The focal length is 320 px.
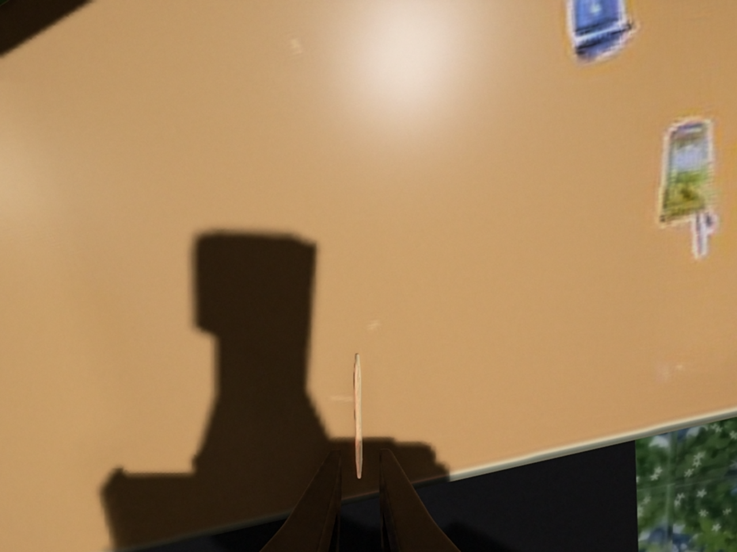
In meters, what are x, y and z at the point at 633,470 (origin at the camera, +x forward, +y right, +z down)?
(0.283, 0.238, 0.175)

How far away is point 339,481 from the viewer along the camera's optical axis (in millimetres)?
88

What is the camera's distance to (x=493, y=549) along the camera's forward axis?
0.303m

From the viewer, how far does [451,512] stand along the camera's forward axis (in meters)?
0.290

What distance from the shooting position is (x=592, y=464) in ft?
0.920

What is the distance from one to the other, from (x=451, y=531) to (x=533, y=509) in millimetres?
79

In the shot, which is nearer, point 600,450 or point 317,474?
point 317,474

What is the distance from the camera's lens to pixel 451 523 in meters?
0.293

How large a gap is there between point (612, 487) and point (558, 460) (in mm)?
63

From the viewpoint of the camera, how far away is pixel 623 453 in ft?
0.912

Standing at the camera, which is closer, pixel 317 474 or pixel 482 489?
pixel 317 474

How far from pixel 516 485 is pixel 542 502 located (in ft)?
0.110

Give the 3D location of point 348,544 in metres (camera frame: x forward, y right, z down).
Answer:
(0.296, -0.019, 0.252)

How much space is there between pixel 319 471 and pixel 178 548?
0.337 metres

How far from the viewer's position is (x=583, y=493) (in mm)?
288

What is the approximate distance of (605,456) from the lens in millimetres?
278

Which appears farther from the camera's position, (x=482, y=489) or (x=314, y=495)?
(x=482, y=489)
